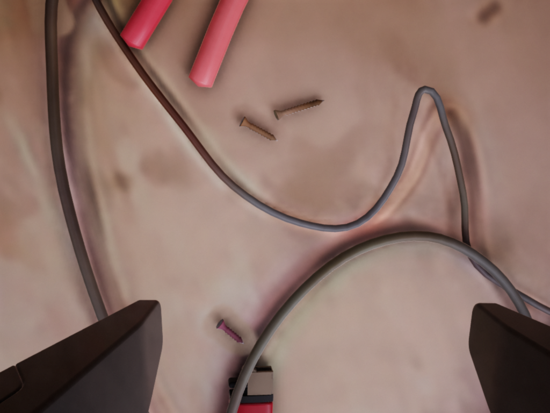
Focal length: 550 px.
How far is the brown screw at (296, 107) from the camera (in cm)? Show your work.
Physical size ≈ 2.6 cm
Opposite edges: (275, 115), (319, 99)
Apparent size = sqrt((319 - 275)^2 + (115 - 99)^2) = 47 px
Depth = focal length * physical size / apparent size = 550 * 2.6 / 47 = 30.4 cm
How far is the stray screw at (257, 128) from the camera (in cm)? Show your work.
Physical size ≈ 2.0 cm
Opposite edges: (241, 121), (274, 136)
Apparent size = sqrt((274 - 241)^2 + (136 - 121)^2) = 36 px
Depth = focal length * physical size / apparent size = 550 * 2.0 / 36 = 30.6 cm
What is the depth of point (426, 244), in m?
0.314
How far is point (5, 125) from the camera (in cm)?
27.7
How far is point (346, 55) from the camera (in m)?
0.299
